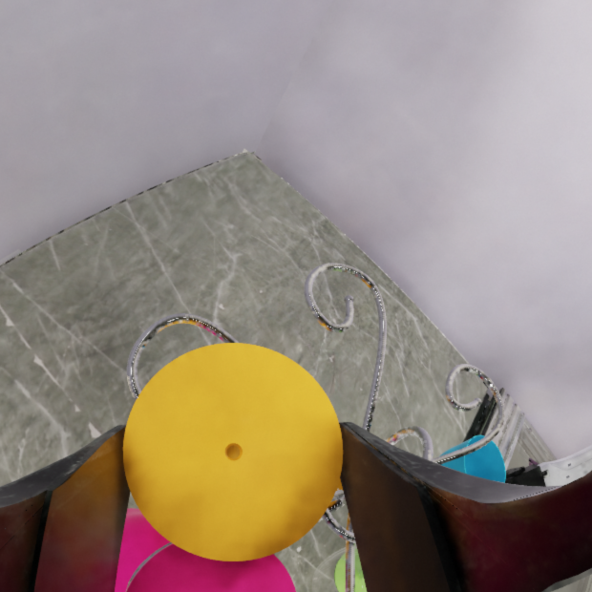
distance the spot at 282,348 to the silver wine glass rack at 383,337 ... 38.8 centimeters.
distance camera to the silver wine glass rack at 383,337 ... 24.5 centimeters.
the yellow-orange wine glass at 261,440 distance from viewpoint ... 13.5 centimeters.
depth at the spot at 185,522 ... 11.8 centimeters.
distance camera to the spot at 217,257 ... 67.0 centimeters.
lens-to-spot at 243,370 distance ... 14.1 centimeters.
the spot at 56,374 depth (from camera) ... 45.4 centimeters.
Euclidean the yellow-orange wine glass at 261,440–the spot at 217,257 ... 55.9 centimeters.
